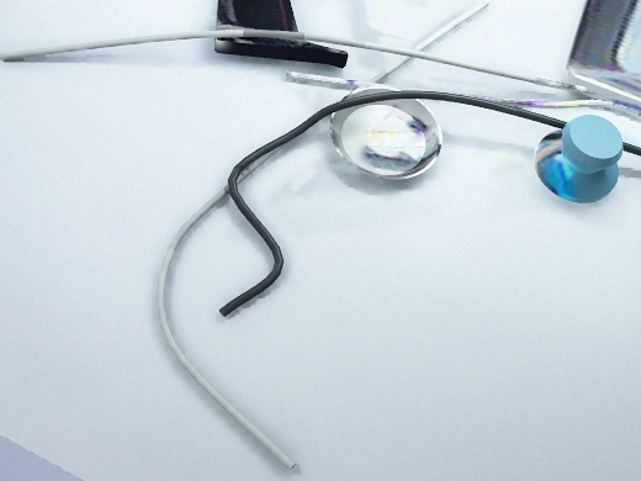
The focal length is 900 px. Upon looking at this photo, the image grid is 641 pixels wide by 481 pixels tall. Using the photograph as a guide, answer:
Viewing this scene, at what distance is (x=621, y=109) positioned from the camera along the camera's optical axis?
630 millimetres

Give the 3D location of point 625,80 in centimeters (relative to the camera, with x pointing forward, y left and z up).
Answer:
(62.8, -21.2, 11.1)

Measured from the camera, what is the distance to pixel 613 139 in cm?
57.3

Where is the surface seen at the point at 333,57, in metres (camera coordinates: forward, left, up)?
(0.606, -0.009, 0.125)

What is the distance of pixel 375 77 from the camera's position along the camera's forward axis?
24.07 inches

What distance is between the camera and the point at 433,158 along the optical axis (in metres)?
0.58

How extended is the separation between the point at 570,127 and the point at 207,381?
0.28 metres

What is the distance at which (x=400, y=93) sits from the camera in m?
0.58

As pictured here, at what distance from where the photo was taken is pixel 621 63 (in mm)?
636

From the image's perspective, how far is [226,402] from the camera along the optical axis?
1.599 feet

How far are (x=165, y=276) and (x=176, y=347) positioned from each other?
1.73 inches

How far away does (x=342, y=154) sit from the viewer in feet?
1.87

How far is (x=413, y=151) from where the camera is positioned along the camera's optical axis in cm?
59.0

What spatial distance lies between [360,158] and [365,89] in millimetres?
51

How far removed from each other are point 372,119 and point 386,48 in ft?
0.16

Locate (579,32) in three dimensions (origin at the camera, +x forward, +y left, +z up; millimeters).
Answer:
(645, -186, 149)
